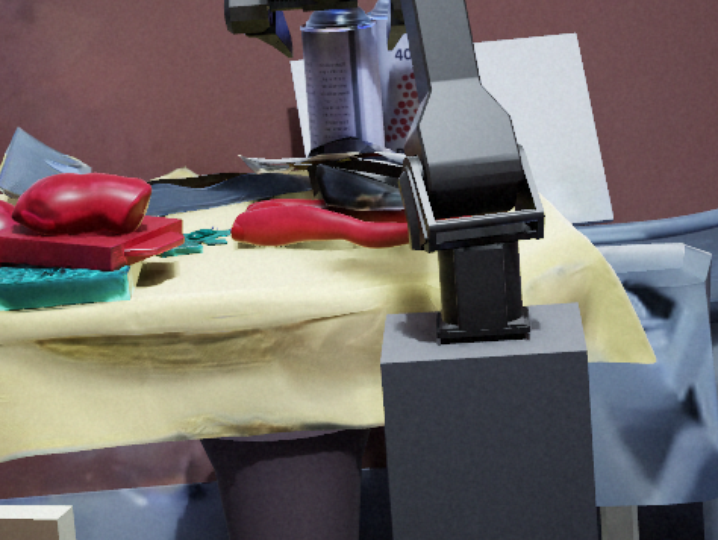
How far off is the crumpled dark grey sheet at (376,172) from whoever took this picture? [feet] Digits only.
=> 7.3
Camera-wise, point (282,214) or point (202,119), which is closer?
=> point (282,214)
What's the camera's distance to point (329,331)? [feet] Digits only.
=> 6.3
Measured from the camera, is point (274,525) farther than point (205,310)? (yes/no)
=> Yes.
Is point (432,389) nearer the camera than point (203,185) is? (yes/no)
=> Yes.
Checking: how far is the crumpled dark grey sheet at (376,172) from point (274,525)? [feet] Digits only.
=> 3.3
